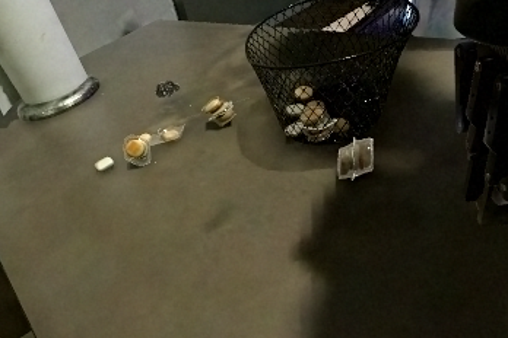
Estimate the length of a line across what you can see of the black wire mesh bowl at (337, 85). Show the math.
Physical size: about 17.7 cm
Opposite edges: (268, 98), (418, 23)
Size in pixels = sqrt((418 - 268)^2 + (98 - 23)^2) = 168 px
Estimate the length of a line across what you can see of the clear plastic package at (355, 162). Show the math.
Physical size: about 3.6 cm
Opposite edges: (355, 138), (355, 176)
Size in pixels = 176 - 138 = 38 px
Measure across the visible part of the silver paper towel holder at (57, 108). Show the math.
Physical size: about 16.6 cm
Opposite edges: (19, 115), (98, 85)
Size in pixels = sqrt((98 - 19)^2 + (115 - 85)^2) = 85 px
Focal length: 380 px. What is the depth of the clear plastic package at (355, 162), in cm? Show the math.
Distance = focal length * physical size / size in pixels = 380 * 3.6 / 38 = 36.0 cm
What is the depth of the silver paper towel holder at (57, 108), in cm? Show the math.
Distance = focal length * physical size / size in pixels = 380 * 16.6 / 85 = 74.2 cm
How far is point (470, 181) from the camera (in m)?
0.270
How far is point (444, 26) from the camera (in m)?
0.637
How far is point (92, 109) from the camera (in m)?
0.704
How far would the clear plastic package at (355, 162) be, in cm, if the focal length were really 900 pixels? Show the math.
Distance = focal length * physical size / size in pixels = 900 * 3.6 / 38 = 85.3 cm
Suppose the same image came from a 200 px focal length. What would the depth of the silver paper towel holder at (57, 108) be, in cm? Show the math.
Distance = focal length * physical size / size in pixels = 200 * 16.6 / 85 = 39.1 cm
